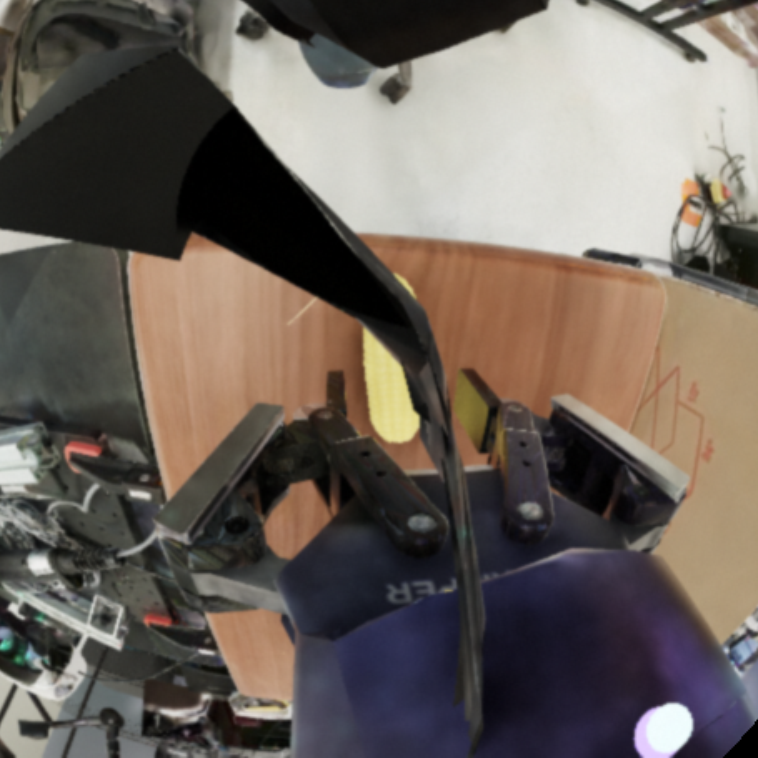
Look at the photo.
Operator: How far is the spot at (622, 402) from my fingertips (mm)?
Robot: 180 millimetres.
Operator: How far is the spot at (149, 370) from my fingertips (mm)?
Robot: 145 millimetres.
